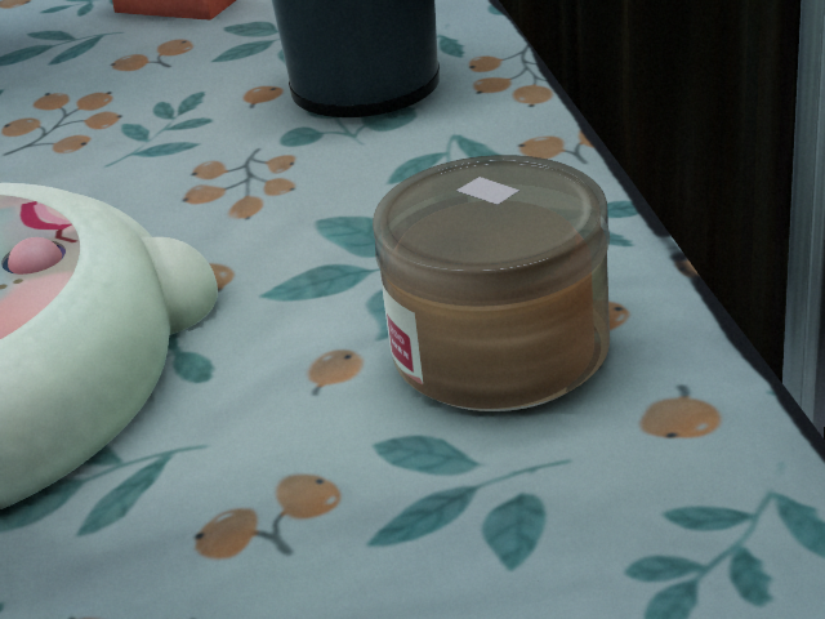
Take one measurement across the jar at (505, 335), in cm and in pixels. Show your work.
True size ~ 8.1 cm
Opposite edges: (389, 345), (609, 327)
Apparent size = sqrt((609 - 389)**2 + (345 - 327)**2) = 221 px
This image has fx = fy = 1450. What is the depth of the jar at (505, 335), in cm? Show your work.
Depth = focal length * true size / apparent size = 1450 * 8.1 / 221 = 53.1 cm
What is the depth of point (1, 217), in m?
0.59
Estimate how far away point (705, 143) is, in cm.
125.7
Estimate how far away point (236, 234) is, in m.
0.66
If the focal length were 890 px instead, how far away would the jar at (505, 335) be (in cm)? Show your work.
Depth = focal length * true size / apparent size = 890 * 8.1 / 221 = 32.6 cm
